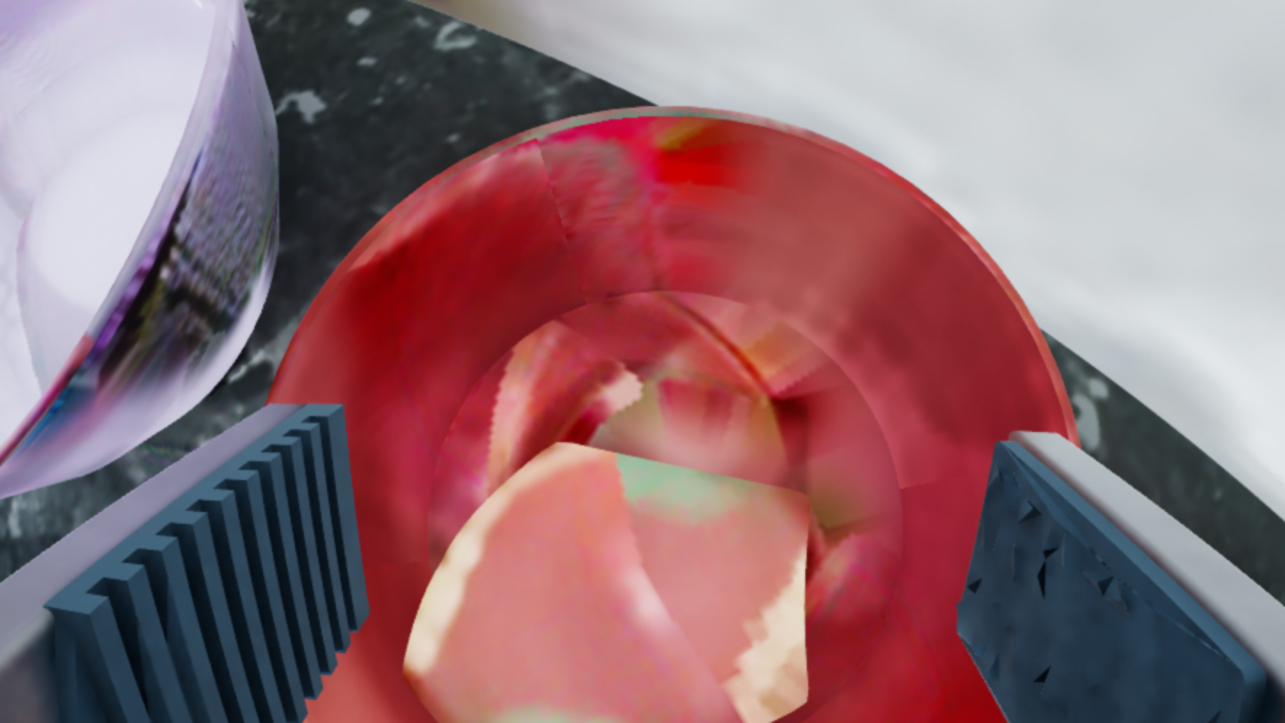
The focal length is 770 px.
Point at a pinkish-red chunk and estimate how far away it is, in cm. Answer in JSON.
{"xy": [563, 648], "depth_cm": 9.7}
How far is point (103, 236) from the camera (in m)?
0.126
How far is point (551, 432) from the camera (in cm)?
13.0
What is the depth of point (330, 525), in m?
0.069
